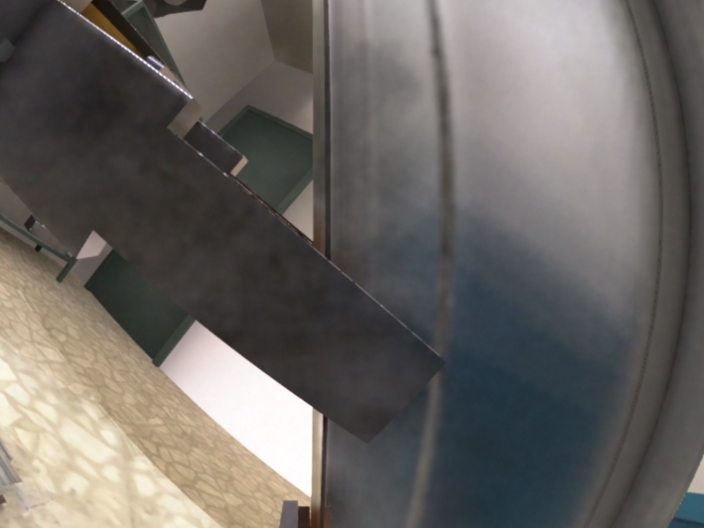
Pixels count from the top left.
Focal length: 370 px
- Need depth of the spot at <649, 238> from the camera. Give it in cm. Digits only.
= 9.2
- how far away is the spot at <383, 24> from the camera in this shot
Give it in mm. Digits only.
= 76
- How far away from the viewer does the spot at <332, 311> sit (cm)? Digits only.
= 4.5
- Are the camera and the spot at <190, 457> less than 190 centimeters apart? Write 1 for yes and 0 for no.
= 1
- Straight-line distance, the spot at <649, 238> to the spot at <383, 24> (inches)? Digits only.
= 4.0
